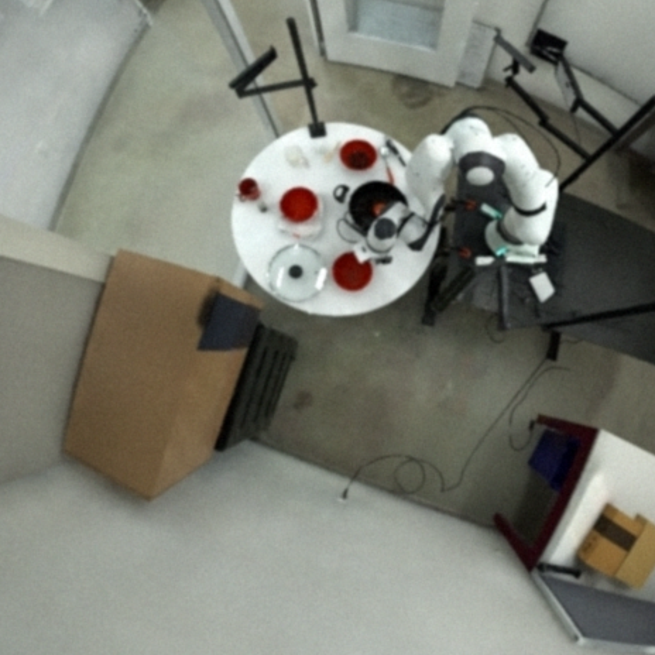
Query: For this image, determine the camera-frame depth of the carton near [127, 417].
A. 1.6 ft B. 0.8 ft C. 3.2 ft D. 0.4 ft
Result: C.
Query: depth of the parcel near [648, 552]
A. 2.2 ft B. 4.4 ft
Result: B.
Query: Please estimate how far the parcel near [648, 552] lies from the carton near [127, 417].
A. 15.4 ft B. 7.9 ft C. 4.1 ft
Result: B.
